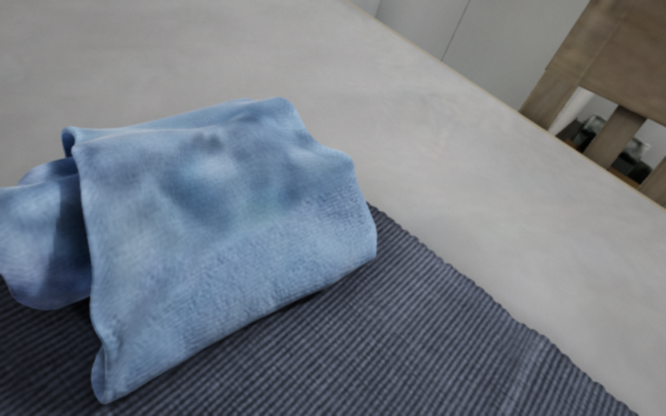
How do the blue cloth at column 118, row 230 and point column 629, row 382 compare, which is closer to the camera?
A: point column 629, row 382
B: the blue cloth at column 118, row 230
B

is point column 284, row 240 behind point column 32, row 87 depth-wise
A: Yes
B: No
B

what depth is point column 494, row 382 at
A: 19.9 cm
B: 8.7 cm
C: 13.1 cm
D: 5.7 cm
A

